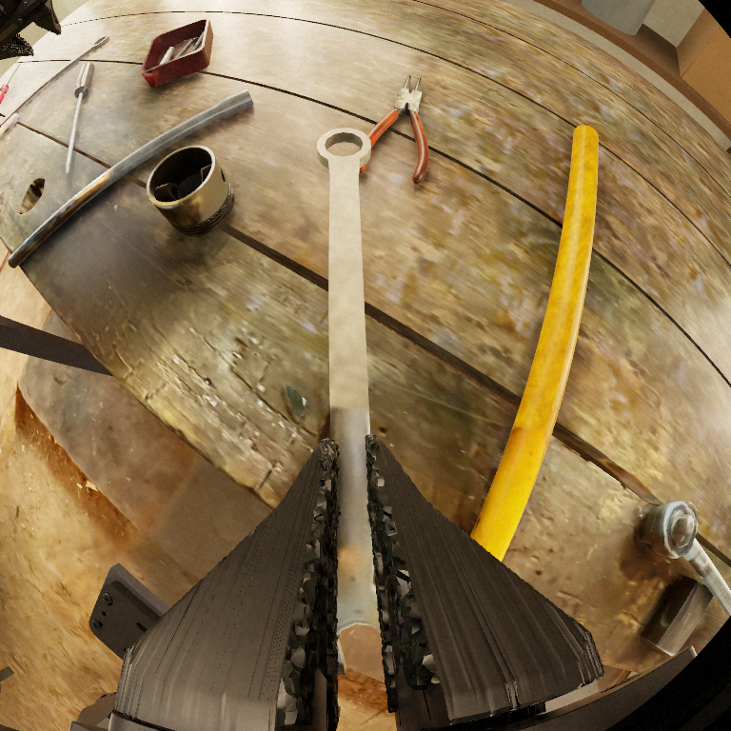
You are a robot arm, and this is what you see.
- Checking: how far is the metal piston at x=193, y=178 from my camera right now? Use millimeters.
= 233
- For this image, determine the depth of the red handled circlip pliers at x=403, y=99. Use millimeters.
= 252
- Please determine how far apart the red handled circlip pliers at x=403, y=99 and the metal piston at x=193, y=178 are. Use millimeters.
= 190
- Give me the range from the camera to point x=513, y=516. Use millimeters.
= 183
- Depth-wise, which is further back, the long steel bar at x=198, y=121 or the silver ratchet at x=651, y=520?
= long steel bar
